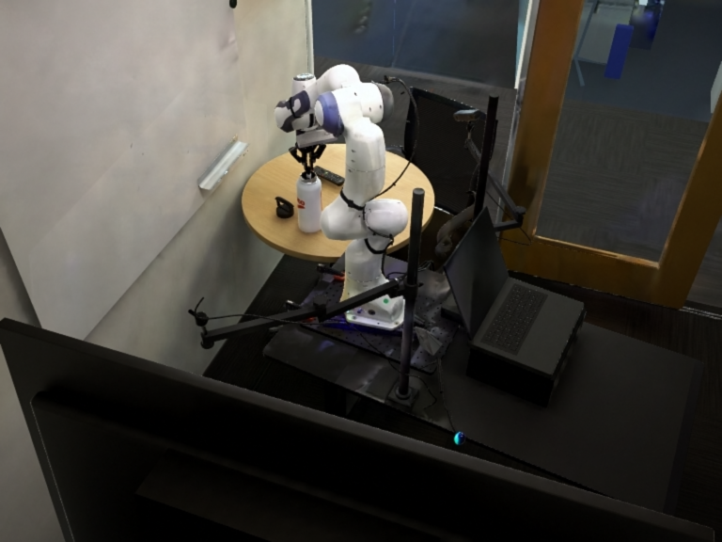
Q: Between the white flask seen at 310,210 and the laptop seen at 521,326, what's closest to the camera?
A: the laptop
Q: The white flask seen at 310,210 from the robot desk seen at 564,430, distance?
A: around 1.18m
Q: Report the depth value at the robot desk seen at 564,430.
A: around 2.02m
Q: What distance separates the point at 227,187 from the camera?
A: around 2.86m
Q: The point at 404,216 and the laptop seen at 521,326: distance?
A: around 0.47m
